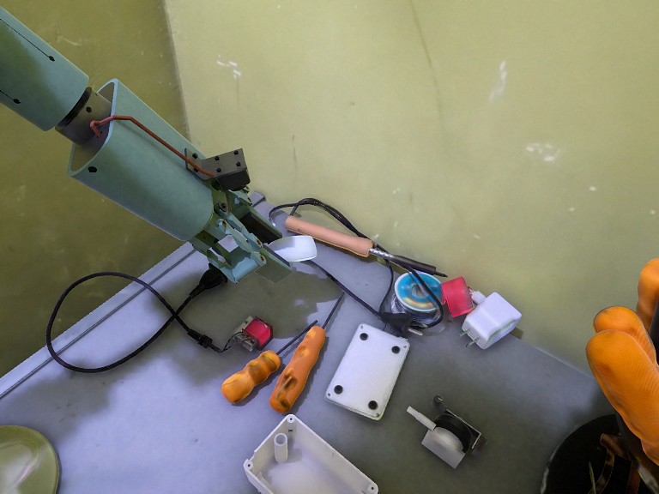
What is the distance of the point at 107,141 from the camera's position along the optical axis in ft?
0.937

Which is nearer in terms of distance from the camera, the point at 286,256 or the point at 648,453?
the point at 648,453

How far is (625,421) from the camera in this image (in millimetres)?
222

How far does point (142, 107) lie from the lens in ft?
1.129

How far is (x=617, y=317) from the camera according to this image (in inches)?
8.70

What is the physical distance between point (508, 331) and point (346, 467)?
0.230 m

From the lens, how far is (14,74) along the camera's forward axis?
0.264 metres

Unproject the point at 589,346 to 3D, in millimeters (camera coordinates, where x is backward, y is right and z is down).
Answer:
(-210, 119, 45)

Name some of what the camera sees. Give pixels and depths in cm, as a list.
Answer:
- red electrical component [258, 329]: 46.6 cm
- white rounded block [296, 249]: 44.9 cm
- white charger [493, 318]: 47.3 cm
- black power cord [400, 320]: 48.3 cm
- white lid [373, 378]: 44.9 cm

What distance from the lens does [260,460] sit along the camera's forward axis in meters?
0.374

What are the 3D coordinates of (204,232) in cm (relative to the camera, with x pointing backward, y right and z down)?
(-37.4, -10.2, -1.2)

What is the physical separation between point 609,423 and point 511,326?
12.1 centimetres

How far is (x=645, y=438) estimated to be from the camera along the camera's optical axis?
21.9 centimetres

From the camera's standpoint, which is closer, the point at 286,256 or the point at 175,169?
the point at 175,169

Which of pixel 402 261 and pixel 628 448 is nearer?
pixel 628 448

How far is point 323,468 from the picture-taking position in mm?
389

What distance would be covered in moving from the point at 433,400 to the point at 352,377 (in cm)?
8.1

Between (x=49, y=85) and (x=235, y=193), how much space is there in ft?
0.563
